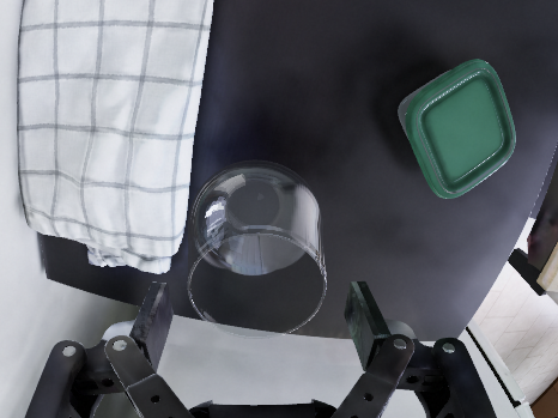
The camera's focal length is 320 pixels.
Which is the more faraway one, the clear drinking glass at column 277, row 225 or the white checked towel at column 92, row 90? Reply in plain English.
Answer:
the white checked towel
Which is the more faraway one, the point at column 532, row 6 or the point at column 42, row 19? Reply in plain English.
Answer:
the point at column 532, row 6
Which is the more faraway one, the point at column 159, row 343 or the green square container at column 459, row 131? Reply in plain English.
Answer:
the green square container at column 459, row 131
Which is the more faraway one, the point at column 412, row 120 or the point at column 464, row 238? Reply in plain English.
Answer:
the point at column 464, row 238
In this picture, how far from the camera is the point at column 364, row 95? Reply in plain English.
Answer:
22.1 centimeters or so.
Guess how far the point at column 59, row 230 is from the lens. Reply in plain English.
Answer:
Roughly 21.6 centimeters from the viewpoint.
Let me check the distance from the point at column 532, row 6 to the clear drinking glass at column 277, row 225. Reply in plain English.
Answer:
Roughly 31.3 centimeters in a straight line.
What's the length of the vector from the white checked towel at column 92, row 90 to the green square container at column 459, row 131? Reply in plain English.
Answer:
That's roughly 26.5 centimeters.
